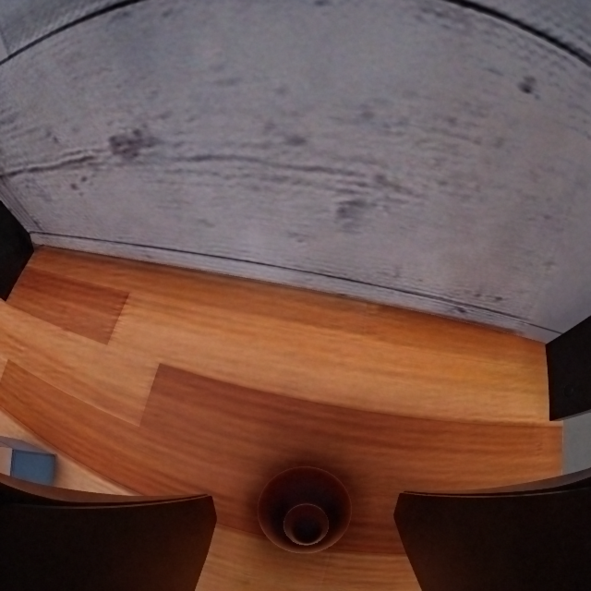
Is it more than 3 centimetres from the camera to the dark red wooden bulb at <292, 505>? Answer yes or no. yes
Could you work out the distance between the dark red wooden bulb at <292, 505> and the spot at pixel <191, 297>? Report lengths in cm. 10.1 centimetres
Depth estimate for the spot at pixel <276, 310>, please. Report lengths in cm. 13.7 centimetres
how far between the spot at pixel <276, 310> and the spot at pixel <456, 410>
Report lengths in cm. 9.2 centimetres
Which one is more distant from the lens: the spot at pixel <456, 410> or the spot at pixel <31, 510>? the spot at pixel <456, 410>
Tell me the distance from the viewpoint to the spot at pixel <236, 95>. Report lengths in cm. 6.5 centimetres
